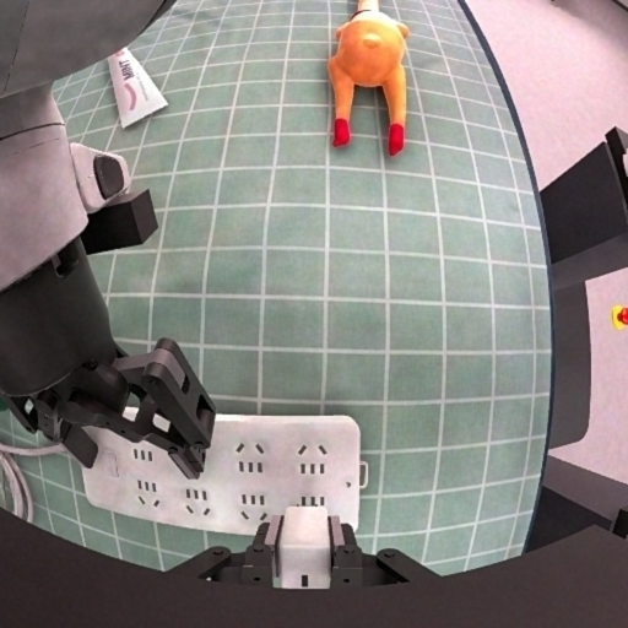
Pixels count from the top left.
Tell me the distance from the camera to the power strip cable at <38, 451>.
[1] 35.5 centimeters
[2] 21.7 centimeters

[2] 21.7 centimeters

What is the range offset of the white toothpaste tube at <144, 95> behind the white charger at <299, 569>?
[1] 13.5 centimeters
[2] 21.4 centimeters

[1] 13.5 centimeters

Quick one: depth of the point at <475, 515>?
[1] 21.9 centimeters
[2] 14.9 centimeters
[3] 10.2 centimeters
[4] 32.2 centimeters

[1] 21.9 centimeters

